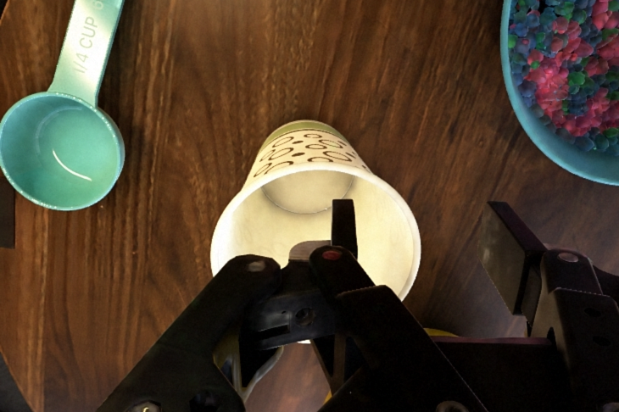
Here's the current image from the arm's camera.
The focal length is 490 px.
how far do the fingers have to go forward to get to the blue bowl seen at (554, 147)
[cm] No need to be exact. 9
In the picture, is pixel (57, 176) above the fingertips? Yep
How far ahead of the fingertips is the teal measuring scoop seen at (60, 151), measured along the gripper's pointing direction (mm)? 118
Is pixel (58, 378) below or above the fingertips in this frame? Below
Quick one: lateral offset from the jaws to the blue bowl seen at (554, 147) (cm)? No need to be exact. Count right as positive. 9
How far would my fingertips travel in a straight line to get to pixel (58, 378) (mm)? 323
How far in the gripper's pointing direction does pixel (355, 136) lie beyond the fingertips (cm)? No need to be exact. 14
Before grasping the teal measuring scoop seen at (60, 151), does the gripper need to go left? Yep
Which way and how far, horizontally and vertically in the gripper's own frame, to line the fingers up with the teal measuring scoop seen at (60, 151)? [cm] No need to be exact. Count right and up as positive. -19, -1
